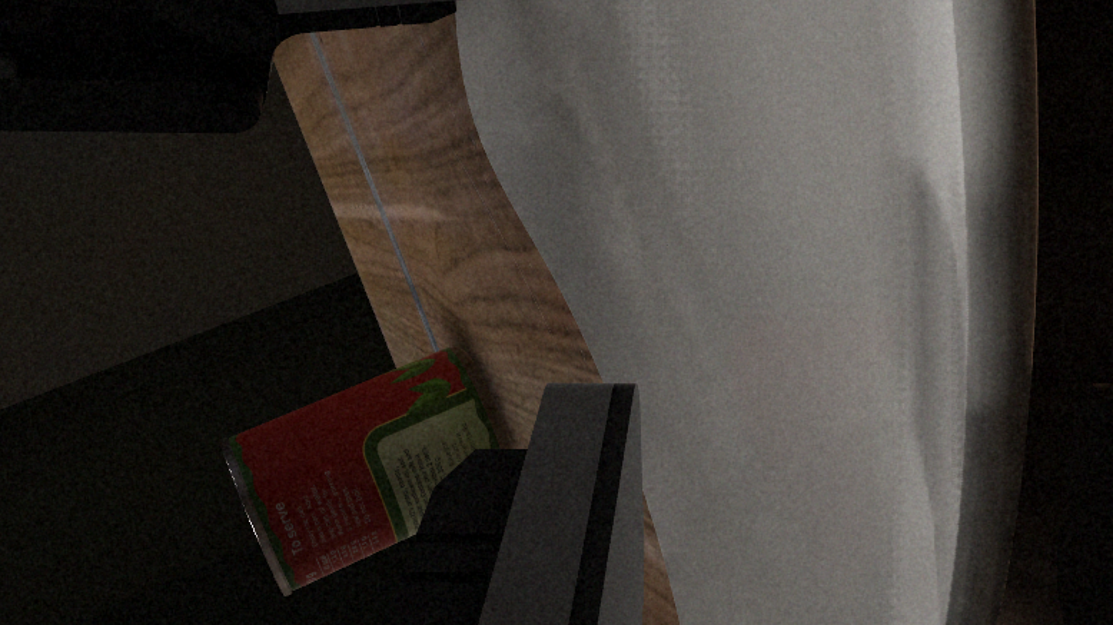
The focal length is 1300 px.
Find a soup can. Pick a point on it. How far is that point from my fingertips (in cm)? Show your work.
Where the fingertips would meet: at (862, 528), depth ~ 9.8 cm
Soup can: at (364, 496), depth ~ 50.5 cm
Ahead = object depth - fingertip depth = 50.5 - 9.8 = 40.7 cm
Right of the fingertips ~ -14.9 cm
Down from the fingertips ~ 7.3 cm
Total distance = sqrt(ahead**2 + right**2 + down**2) = sqrt(40.7**2 + (-14.9)**2 + 7.3**2) = 44.0 cm
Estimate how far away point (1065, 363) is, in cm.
15.0
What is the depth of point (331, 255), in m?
1.870
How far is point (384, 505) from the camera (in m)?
0.509
